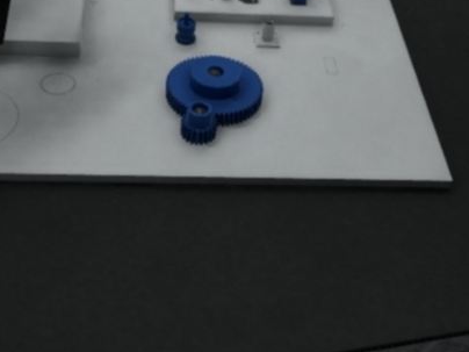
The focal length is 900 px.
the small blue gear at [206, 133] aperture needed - 2.2 centimeters
